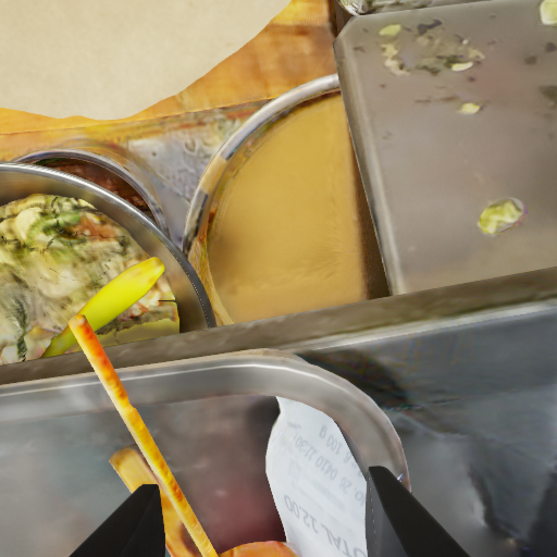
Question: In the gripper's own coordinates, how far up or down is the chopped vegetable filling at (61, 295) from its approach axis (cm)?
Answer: Down 15.1 cm

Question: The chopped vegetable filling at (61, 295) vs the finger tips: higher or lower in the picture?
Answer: Higher

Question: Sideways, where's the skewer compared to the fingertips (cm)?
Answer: Left 3.2 cm

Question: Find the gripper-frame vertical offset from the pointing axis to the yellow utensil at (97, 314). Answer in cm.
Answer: Down 15.8 cm

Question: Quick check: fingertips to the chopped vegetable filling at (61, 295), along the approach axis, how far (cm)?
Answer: ~38.6 cm

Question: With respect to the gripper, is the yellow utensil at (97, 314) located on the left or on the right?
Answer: Left

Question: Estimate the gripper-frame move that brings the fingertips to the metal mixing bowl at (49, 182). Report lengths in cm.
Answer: Left 16.0 cm / down 5.4 cm / forward 37.2 cm

